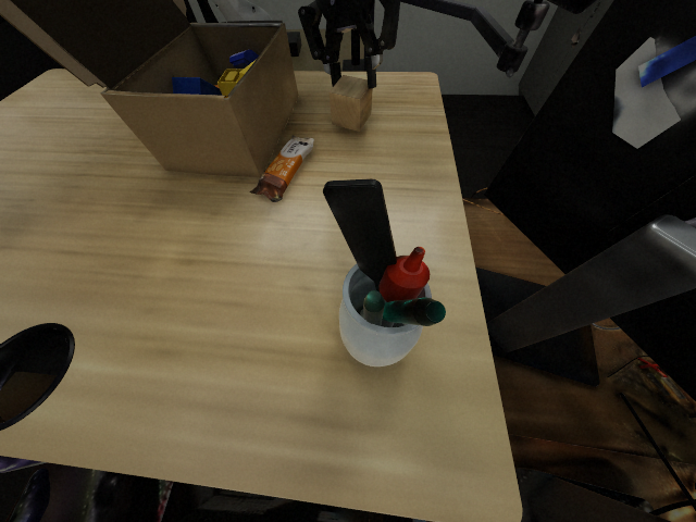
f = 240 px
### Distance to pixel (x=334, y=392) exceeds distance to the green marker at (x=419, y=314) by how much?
With the green marker at (x=419, y=314) set to zero depth, pixel (x=334, y=392) sits at 10.8 cm.

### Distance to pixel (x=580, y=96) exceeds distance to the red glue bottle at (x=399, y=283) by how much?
With the red glue bottle at (x=399, y=283) set to zero depth, pixel (x=580, y=96) sits at 18.5 cm.

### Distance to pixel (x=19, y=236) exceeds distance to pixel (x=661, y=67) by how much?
With pixel (x=661, y=67) set to zero depth, pixel (x=19, y=236) sits at 6.6 cm.

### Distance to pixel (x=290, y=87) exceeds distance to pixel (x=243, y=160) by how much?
With pixel (x=243, y=160) set to zero depth, pixel (x=290, y=87) sits at 9.3 cm.

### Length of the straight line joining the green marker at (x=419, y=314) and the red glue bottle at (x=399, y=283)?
Measured point to point, the green marker at (x=419, y=314) and the red glue bottle at (x=399, y=283) are 3.3 cm apart.

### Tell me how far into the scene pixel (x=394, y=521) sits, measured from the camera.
The camera is separated from pixel (x=394, y=521) by 89.8 cm.

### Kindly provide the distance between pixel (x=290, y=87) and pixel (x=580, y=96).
From pixel (x=290, y=87) to pixel (x=580, y=96) it is 43.4 cm.

